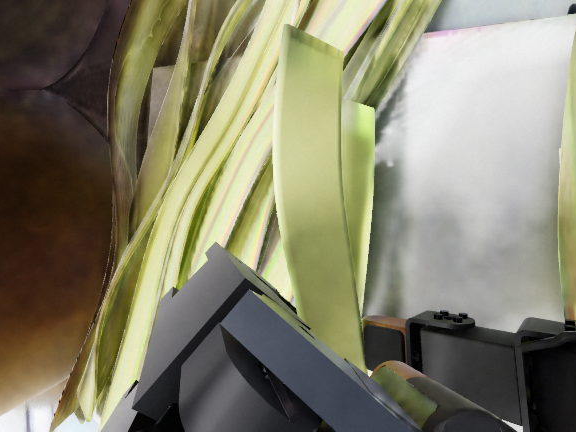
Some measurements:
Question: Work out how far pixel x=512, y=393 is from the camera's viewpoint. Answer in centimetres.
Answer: I'd say 9.0 centimeters.

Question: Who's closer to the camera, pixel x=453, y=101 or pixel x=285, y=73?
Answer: Pixel x=285, y=73 is the nearer one.

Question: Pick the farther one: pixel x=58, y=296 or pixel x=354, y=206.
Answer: Pixel x=58, y=296 is deeper.

